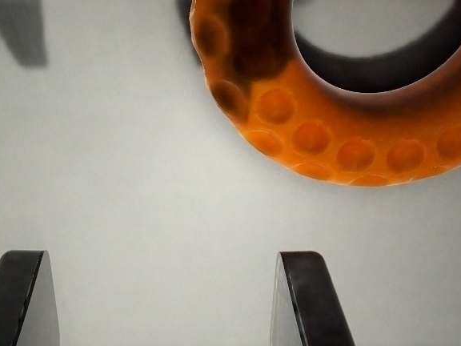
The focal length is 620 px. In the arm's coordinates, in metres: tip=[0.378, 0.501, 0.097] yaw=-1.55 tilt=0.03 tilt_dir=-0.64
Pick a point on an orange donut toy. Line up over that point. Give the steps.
Orange donut toy: at (440, 118)
Spot straight below the gripper: (160, 127)
Offset right in the image ≈ 0.062 m
Offset up in the image ≈ 0.012 m
Image right, in the arm's axes = (cos(yaw), sin(yaw)) = (cos(-1.55), sin(-1.55)) = (0.021, -1.000)
Image up, in the arm's axes = (-sin(yaw), cos(yaw)) = (1.000, 0.021)
Move = offset right × image right + offset up × image up = 0.062 × (0.021, -1.000) + 0.012 × (1.000, 0.021) = (0.013, -0.062) m
Goal = tip + move = (0.378, 0.501) + (0.013, -0.062) = (0.391, 0.439) m
Distance to move = √(0.013² + (-0.062)²) = 0.063 m
Lined up already (within 0.02 m)? 0.063 ≥ 0.02, so no
